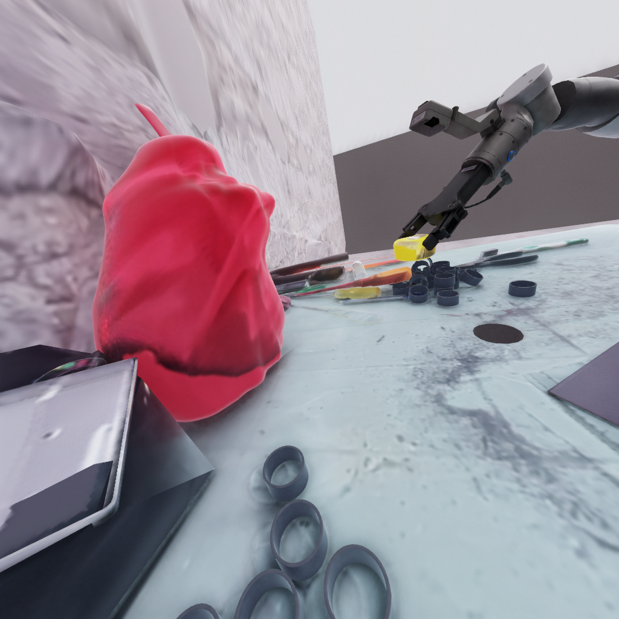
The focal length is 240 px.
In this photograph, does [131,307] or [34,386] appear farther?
[131,307]

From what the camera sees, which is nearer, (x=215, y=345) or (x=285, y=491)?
(x=285, y=491)

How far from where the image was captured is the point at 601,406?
0.556 feet

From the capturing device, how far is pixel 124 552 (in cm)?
11.5

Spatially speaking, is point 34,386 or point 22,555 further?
point 34,386

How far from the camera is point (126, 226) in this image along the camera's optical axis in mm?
199

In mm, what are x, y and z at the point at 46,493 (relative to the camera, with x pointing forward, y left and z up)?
(99, 109, -76)

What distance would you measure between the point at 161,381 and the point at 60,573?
11.4cm

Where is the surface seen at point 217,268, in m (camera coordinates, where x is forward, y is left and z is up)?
(0.208, 0.080, 0.036)

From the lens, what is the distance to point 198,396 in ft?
0.673

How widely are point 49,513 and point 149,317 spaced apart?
0.122 metres

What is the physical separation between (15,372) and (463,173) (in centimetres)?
57.8

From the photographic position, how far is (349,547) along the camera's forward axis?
11.9cm

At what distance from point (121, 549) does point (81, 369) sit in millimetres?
127

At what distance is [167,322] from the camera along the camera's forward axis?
0.185 meters

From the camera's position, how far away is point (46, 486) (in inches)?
3.98

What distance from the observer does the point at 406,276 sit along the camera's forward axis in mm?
433
